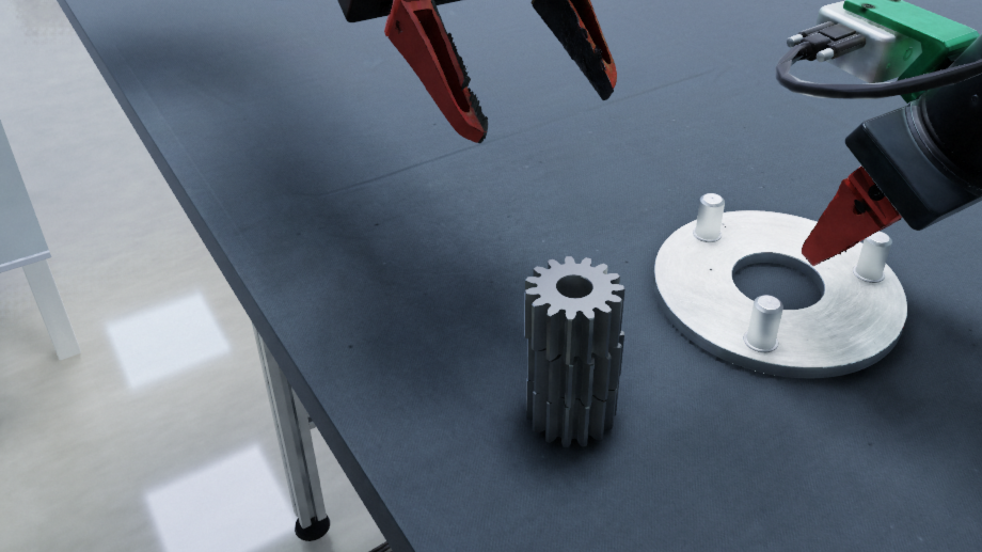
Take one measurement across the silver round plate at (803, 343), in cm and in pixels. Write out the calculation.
Physical span ~ 13.5 cm
Edges: (655, 264), (904, 321)
Span in pixels = sqrt((904 - 655)**2 + (321 - 264)**2) = 255 px
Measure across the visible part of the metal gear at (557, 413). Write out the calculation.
Physical span ~ 4.1 cm
Edges: (526, 412), (615, 415)
Span in pixels = sqrt((615 - 526)**2 + (415 - 412)**2) = 89 px
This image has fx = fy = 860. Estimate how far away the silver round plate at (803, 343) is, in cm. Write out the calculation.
Depth = focal length * physical span / span in pixels = 860 * 13.5 / 255 = 45.5 cm
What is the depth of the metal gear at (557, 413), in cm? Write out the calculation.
Depth = focal length * physical span / span in pixels = 860 * 4.1 / 89 = 39.6 cm
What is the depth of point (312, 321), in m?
0.453
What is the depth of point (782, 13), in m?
0.841
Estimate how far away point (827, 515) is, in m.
0.361
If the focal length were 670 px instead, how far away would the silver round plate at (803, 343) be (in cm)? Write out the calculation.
Depth = focal length * physical span / span in pixels = 670 * 13.5 / 255 = 35.5 cm
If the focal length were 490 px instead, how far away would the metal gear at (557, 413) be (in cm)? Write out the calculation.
Depth = focal length * physical span / span in pixels = 490 * 4.1 / 89 = 22.6 cm
